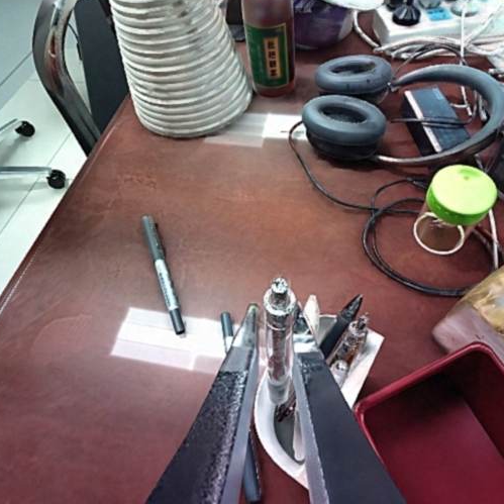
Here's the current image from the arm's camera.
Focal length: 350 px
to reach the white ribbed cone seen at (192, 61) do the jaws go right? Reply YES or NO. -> NO
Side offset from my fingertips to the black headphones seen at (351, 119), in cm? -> right by 9 centimeters
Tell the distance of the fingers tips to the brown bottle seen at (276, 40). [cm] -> ~38 centimeters
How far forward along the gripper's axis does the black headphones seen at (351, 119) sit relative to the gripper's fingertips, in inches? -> ~12 inches
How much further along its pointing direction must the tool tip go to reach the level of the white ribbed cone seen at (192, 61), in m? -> ~0.34 meters
